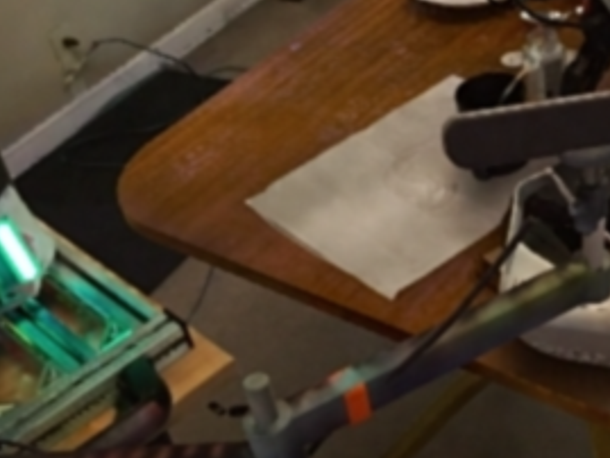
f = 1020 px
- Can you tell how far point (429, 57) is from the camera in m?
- around 1.45 meters
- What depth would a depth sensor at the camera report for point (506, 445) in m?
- around 1.86 meters
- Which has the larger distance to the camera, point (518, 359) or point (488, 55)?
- point (488, 55)
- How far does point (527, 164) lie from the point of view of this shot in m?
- around 1.20 meters
